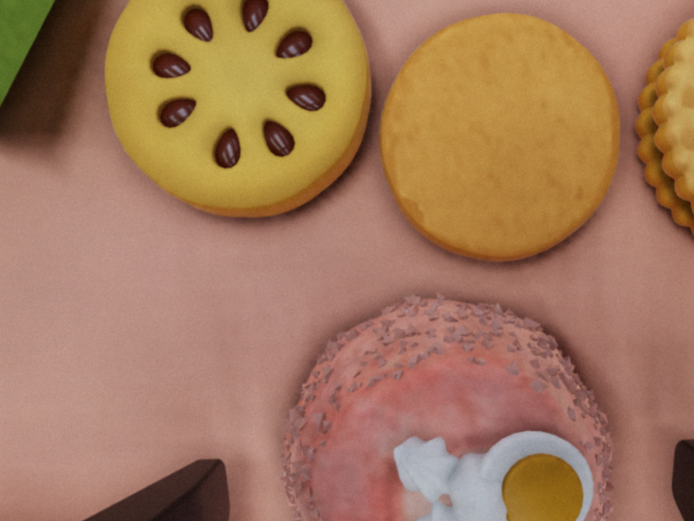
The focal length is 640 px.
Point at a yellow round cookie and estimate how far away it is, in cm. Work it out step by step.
Pixel: (242, 69)
Edges: (117, 20), (361, 142)
Apparent size = √((361 − 117)² + (142 − 20)²) = 273 px
Actual size ≈ 4.6 cm
Depth = focal length × actual size / apparent size = 640 × 4.6 / 273 = 10.8 cm
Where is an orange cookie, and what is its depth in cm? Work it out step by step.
Pixel: (544, 112)
Edges: (499, 13), (499, 261)
Apparent size = 261 − 13 = 248 px
Actual size ≈ 4.3 cm
Depth = focal length × actual size / apparent size = 640 × 4.3 / 248 = 11.1 cm
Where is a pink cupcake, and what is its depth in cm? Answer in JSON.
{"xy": [409, 446], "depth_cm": 8.7}
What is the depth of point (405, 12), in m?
0.12
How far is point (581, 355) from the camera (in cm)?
12.0
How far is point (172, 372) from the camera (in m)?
0.12
